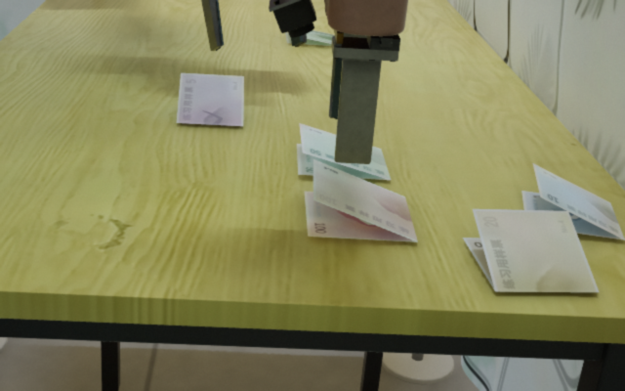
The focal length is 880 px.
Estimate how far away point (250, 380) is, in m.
1.68
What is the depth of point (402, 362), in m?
1.76
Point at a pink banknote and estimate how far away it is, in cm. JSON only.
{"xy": [351, 198], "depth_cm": 60.1}
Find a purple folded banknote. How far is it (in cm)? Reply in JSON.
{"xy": [221, 95], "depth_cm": 78.8}
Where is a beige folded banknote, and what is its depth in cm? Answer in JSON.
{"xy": [526, 251], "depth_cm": 55.6}
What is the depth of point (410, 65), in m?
1.01
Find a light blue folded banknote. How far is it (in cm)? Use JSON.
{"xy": [597, 213], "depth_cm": 63.5}
